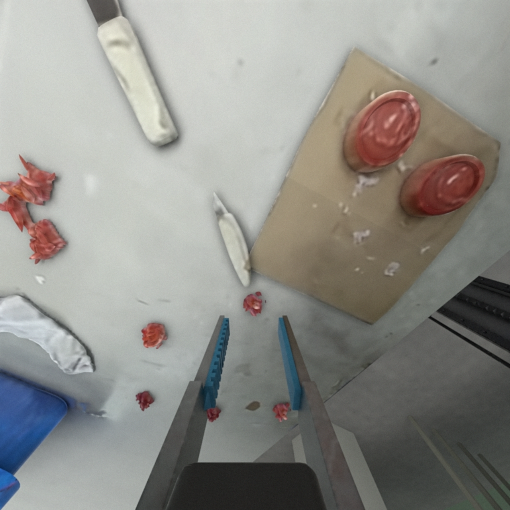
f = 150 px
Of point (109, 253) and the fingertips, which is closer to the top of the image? point (109, 253)
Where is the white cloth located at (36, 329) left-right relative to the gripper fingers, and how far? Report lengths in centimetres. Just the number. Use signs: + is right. -21.4
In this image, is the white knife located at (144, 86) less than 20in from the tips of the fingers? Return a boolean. true
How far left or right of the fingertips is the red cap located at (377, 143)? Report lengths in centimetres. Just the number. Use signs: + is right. +8.0
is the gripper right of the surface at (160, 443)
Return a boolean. true
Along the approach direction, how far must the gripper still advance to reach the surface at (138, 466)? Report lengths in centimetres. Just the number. 3.1
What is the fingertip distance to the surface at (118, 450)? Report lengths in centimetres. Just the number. 33.7
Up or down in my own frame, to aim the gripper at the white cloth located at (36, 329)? down
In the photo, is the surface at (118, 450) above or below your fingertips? below
